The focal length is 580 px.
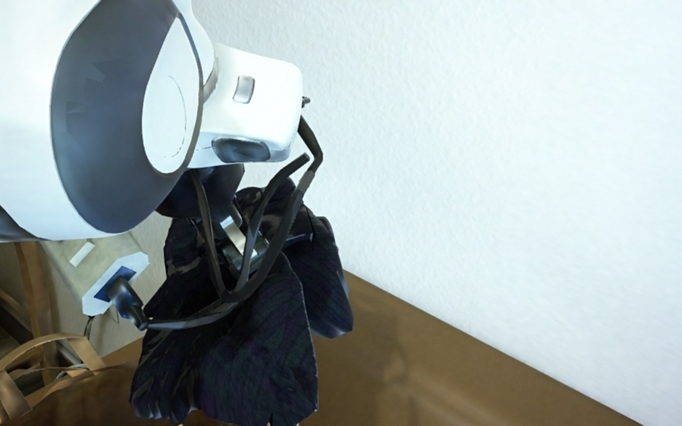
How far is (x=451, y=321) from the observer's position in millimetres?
773

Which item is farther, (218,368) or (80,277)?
(218,368)

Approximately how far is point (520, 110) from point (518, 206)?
0.358 ft

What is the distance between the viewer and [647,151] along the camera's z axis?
1.840 feet

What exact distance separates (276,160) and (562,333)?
1.575 feet

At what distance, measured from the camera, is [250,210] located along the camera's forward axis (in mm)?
580

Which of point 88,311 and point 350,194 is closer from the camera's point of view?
point 88,311

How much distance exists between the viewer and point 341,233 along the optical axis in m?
0.85

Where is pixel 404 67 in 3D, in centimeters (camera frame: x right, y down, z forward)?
(7.6, -17.5, 69.9)

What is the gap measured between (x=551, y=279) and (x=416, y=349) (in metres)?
0.18

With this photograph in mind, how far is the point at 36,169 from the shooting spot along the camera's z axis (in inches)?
7.71

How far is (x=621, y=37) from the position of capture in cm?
54.4

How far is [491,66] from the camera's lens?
631mm

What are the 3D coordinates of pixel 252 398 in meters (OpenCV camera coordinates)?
(-0.064, 0.135, 0.425)

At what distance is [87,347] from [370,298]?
0.36 metres

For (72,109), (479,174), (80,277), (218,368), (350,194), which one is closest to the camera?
(72,109)

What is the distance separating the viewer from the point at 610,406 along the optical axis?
0.67m
